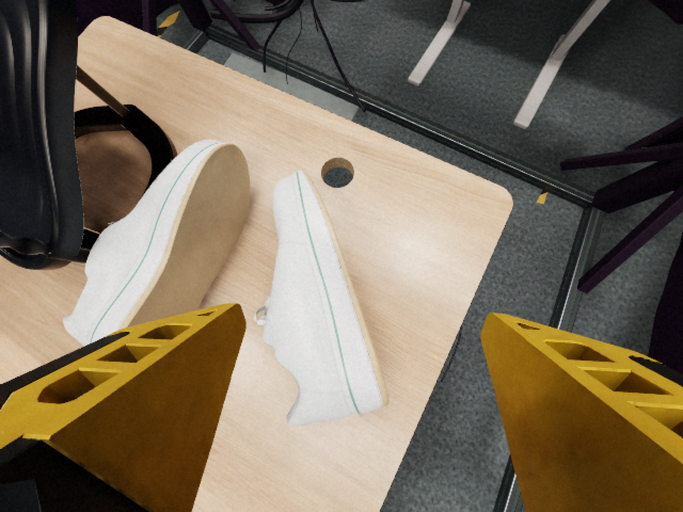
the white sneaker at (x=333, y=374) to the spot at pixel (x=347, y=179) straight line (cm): 89.6
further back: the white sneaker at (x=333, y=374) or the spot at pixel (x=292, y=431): spot at pixel (x=292, y=431)
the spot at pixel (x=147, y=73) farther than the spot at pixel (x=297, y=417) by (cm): 18.1
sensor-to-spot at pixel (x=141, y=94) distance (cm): 39.8
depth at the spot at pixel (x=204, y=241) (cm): 28.1
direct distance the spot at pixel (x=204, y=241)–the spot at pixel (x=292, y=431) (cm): 25.1
